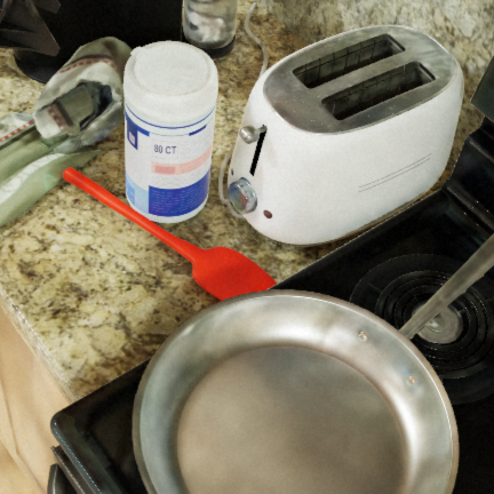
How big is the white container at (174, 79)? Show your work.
Actual size: about 22.9 cm
Edge pixels: (170, 41), (170, 222)
Apparent size = 222 - 41 = 181 px
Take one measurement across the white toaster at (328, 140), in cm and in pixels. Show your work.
Actual size: about 30.8 cm
Edge pixels: (228, 187), (464, 78)
Apparent size = sqrt((464 - 228)^2 + (187 - 78)^2) = 260 px
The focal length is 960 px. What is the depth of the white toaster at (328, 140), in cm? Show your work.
Depth = focal length * actual size / apparent size = 960 * 30.8 / 260 = 113.7 cm
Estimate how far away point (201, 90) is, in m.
1.062
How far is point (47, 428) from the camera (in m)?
1.426
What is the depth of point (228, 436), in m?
0.957
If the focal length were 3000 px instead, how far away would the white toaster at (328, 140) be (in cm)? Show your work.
Depth = focal length * actual size / apparent size = 3000 * 30.8 / 260 = 355.4 cm
